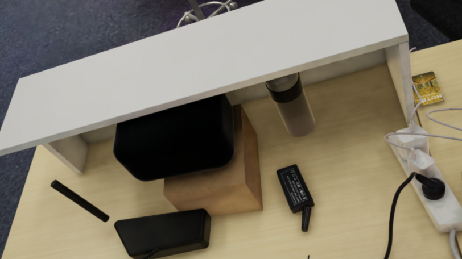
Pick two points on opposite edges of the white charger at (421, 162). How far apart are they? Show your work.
True size ~ 4.8 cm
Edges: (407, 158), (435, 167)
Size in the image = sqrt((435 - 407)**2 + (167 - 158)**2) = 29 px
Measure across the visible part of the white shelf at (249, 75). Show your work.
True size ~ 80.2 cm
Edges: (7, 111), (409, 52)
Size in the image = sqrt((409 - 7)**2 + (111 - 52)**2) = 406 px
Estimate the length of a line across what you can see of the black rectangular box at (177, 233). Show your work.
True size ~ 18.4 cm
Edges: (122, 242), (210, 229)
Size in the image = sqrt((210 - 122)**2 + (242 - 229)**2) = 89 px
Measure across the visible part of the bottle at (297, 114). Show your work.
True size ~ 6.2 cm
Edges: (282, 120), (310, 109)
Size in the image = sqrt((310 - 282)**2 + (120 - 109)**2) = 30 px
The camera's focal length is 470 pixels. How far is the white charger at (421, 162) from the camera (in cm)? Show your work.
Distance from the camera = focal length * true size / size in the image = 470 * 4.8 / 29 = 77.8 cm
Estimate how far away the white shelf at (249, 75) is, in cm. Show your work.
Distance from the camera = focal length * true size / size in the image = 470 * 80.2 / 406 = 92.8 cm
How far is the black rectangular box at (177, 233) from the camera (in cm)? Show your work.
Distance from the camera = focal length * true size / size in the image = 470 * 18.4 / 89 = 97.2 cm
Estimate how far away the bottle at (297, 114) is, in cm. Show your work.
Distance from the camera = focal length * true size / size in the image = 470 * 6.2 / 30 = 97.1 cm
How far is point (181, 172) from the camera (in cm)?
87.8
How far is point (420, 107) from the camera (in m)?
0.948
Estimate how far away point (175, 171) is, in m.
0.874
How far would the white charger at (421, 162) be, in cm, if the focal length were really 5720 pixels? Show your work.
Distance from the camera = focal length * true size / size in the image = 5720 * 4.8 / 29 = 946.8 cm
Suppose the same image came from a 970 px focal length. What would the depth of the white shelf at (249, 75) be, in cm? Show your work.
Distance from the camera = focal length * true size / size in the image = 970 * 80.2 / 406 = 191.6 cm
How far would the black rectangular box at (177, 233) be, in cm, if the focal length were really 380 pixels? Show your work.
Distance from the camera = focal length * true size / size in the image = 380 * 18.4 / 89 = 78.6 cm
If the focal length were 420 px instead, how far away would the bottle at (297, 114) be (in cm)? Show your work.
Distance from the camera = focal length * true size / size in the image = 420 * 6.2 / 30 = 86.8 cm
